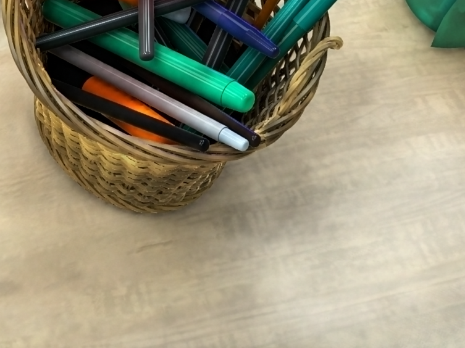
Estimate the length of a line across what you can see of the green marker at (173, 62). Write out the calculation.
Real size ≈ 1.5 cm
Edge pixels: (166, 78), (178, 53)
Apparent size = √((178 − 166)² + (78 − 53)²) = 28 px
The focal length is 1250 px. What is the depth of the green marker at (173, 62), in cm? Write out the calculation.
Depth = focal length × real size / apparent size = 1250 × 1.5 / 28 = 67.0 cm
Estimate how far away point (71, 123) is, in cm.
60.0
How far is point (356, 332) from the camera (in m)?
0.685
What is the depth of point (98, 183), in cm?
69.5
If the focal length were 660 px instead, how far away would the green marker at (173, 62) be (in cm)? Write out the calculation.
Depth = focal length × real size / apparent size = 660 × 1.5 / 28 = 35.4 cm
